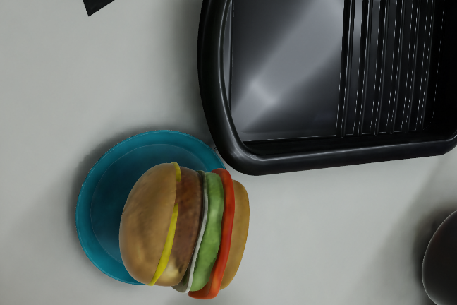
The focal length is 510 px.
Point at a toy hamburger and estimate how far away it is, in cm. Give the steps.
Position in the image: (197, 229)
Edges: (122, 211), (246, 242)
Size in pixels = √((246 - 122)² + (242 - 211)²) = 128 px
True size ≈ 6.8 cm
Distance = focal length · true size / size in pixels = 510 · 6.8 / 128 = 27.1 cm
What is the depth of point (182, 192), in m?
0.267
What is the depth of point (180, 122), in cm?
32.3
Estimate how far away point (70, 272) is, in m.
0.304
